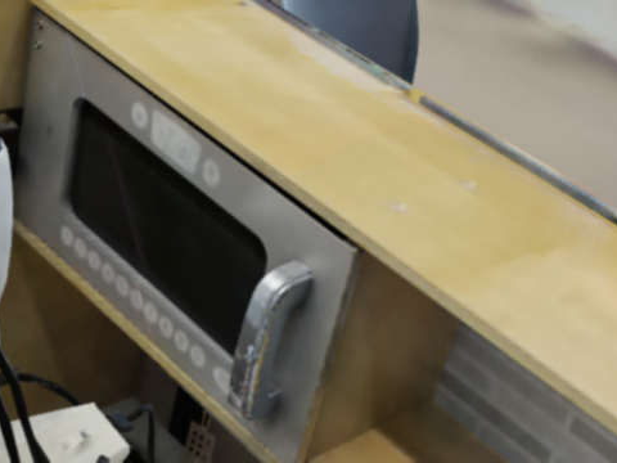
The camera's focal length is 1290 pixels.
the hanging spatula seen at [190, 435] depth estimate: 1026 mm.
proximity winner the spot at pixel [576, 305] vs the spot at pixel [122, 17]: The spot at pixel [576, 305].
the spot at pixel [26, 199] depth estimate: 932 mm.
